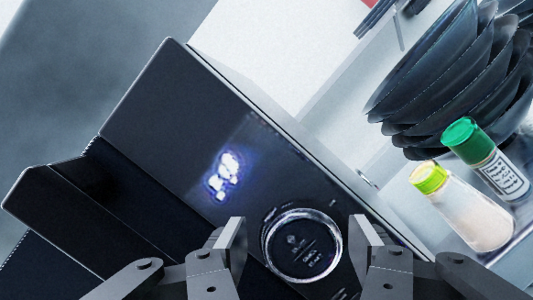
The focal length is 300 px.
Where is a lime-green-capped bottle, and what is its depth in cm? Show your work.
Pixel: (469, 217)
Edge pixels: (441, 185), (504, 243)
Size in pixels = sqrt((504 - 441)**2 + (243 - 185)**2) = 86 px
True size ~ 7.1 cm
Distance = focal length * true size / size in pixels = 300 * 7.1 / 86 = 24.8 cm
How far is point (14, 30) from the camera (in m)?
0.21
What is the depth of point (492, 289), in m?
0.09
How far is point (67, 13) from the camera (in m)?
0.24
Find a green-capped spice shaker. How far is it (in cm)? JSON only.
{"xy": [496, 175], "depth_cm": 25.7}
